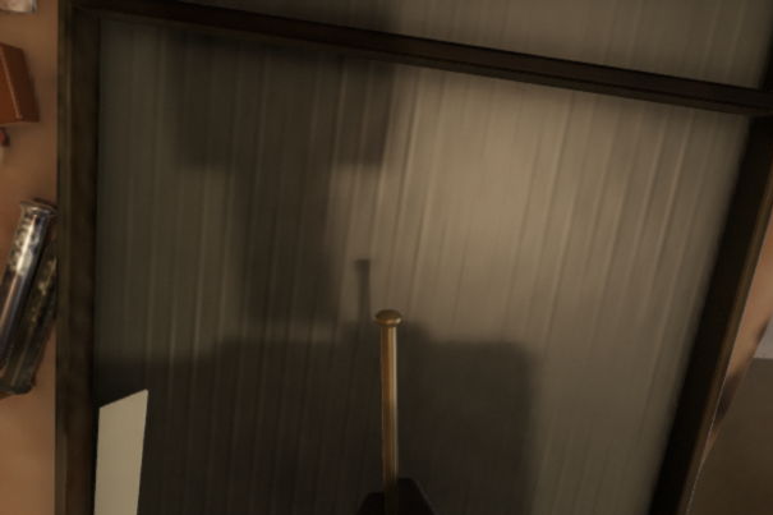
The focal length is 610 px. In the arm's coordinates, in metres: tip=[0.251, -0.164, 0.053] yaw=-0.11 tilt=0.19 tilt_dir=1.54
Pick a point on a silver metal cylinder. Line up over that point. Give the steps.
Silver metal cylinder: at (13, 285)
Where the gripper would land: (393, 415)
Error right in the image: about -0.085 m
Error up in the image: about 0.035 m
Image right, in the arm's axes = (cos(yaw), sin(yaw)) = (cos(-0.11), sin(-0.11)) = (0.994, -0.110)
Image up, in the arm's axes = (-sin(yaw), cos(yaw)) = (0.110, 0.994)
Move = error right * image right + error up * image up = -0.085 * (0.994, -0.110) + 0.035 * (0.110, 0.994) = (-0.081, 0.044) m
Target = tip + move = (0.251, -0.164) + (-0.081, 0.044) = (0.170, -0.120) m
Distance to move = sqrt((-0.081)^2 + 0.044^2) = 0.092 m
Lined up before moving (within 0.02 m)? 0.092 >= 0.02, so no
